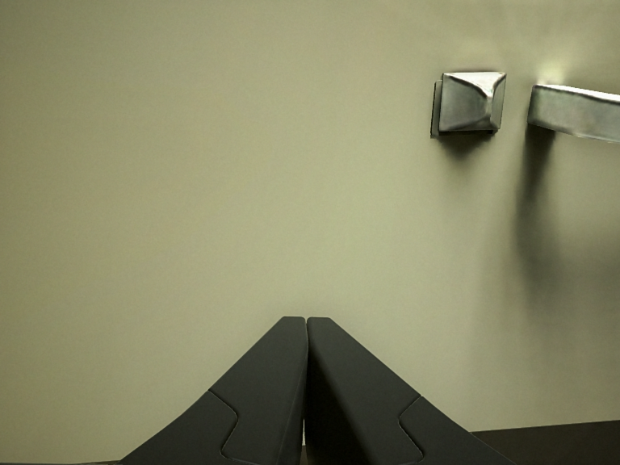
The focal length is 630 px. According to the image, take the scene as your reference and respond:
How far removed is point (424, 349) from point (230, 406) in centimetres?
9.9

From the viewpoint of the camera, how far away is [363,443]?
6.6 cm

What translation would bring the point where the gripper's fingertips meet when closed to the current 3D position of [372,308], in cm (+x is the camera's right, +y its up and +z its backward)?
(1.7, 0.1, -4.4)

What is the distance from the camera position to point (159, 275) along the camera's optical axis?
14.2 centimetres

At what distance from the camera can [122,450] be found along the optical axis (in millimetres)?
155

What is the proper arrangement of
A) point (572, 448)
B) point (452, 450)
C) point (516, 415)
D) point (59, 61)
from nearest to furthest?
point (452, 450), point (59, 61), point (516, 415), point (572, 448)

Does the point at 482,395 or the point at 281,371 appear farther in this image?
the point at 482,395

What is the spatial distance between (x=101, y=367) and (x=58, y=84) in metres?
0.06

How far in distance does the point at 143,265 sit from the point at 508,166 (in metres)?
0.09

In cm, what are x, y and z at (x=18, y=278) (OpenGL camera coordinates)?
(-6.3, -1.0, -13.6)

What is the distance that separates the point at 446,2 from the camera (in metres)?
0.14

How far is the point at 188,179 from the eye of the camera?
137 millimetres

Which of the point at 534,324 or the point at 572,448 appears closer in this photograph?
the point at 534,324

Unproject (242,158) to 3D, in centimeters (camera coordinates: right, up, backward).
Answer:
(-1.5, 1.6, -13.7)

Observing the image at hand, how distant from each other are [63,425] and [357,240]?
8.2 centimetres

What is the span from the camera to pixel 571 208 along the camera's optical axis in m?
0.16

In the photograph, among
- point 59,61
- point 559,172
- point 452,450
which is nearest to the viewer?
point 452,450

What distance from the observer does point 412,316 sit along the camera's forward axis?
16.0 cm

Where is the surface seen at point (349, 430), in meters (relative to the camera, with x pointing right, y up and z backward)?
(0.004, -0.022, -0.072)

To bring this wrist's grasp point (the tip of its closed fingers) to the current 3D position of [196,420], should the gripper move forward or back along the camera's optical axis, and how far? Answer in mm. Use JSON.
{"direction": "back", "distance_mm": 44}

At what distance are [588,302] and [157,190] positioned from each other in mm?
116

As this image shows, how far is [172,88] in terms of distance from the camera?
13.0 cm

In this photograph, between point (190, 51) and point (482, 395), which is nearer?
point (190, 51)

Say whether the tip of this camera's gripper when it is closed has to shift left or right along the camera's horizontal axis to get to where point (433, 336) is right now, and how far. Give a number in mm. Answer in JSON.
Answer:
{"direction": "right", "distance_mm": 33}

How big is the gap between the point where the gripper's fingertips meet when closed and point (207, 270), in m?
0.04

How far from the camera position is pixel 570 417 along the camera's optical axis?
0.599 ft

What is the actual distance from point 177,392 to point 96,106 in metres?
0.07
